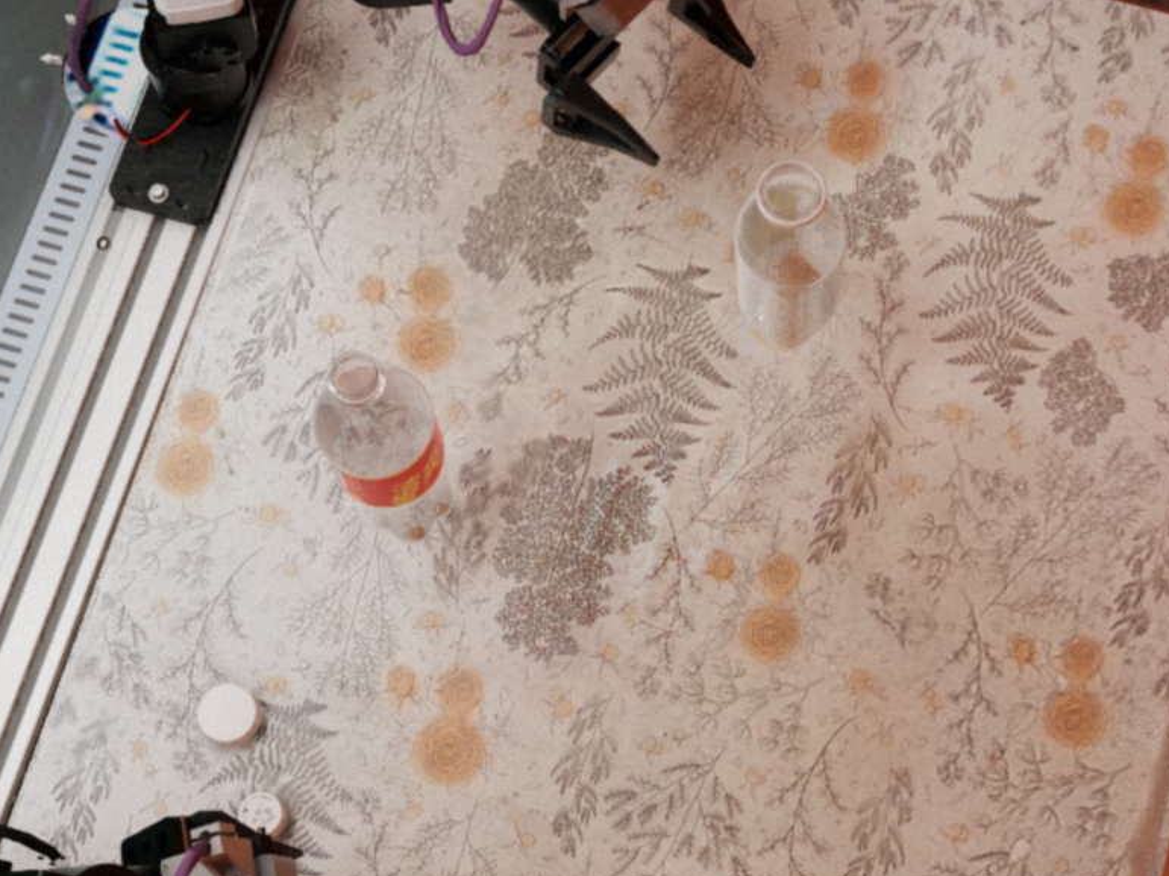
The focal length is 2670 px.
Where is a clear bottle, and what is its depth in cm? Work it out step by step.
Pixel: (777, 240)
Edge pixels: (735, 255), (845, 255)
Span in pixels = 845 - 735 = 110 px
Real span ≈ 7.0 cm
Distance = focal length * real span / span in pixels = 2670 * 7.0 / 110 = 169.9 cm
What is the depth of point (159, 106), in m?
1.821
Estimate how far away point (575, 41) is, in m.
1.690
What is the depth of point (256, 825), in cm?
168.0
